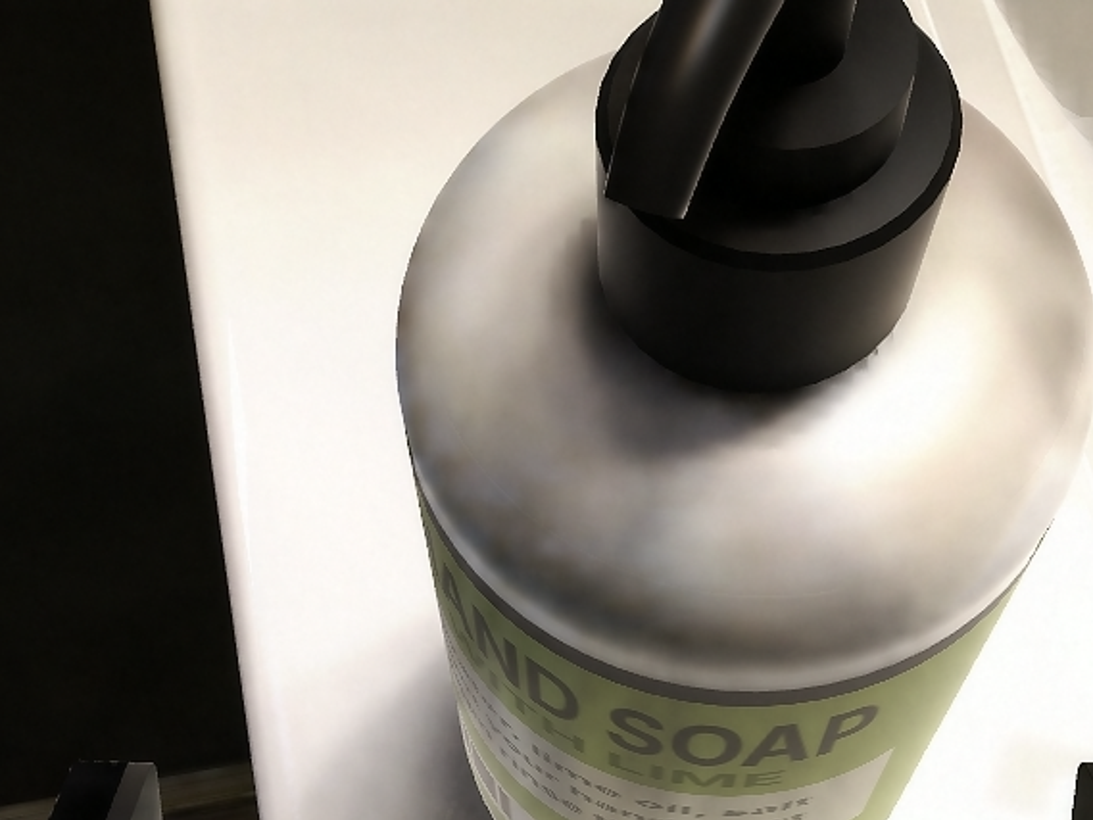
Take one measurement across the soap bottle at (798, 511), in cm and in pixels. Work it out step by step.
True size ≈ 5.8 cm
Edge pixels: (409, 457), (1040, 545)
Size in the image = √((1040 - 409)² + (545 - 457)²) = 637 px
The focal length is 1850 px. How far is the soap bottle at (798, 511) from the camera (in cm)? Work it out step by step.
Distance from the camera = focal length × true size / size in the image = 1850 × 5.8 / 637 = 16.8 cm
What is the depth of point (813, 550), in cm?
15.7
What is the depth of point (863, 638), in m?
0.163
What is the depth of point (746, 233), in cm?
14.1
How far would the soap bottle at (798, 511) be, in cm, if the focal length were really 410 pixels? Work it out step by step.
Distance from the camera = focal length × true size / size in the image = 410 × 5.8 / 637 = 3.7 cm
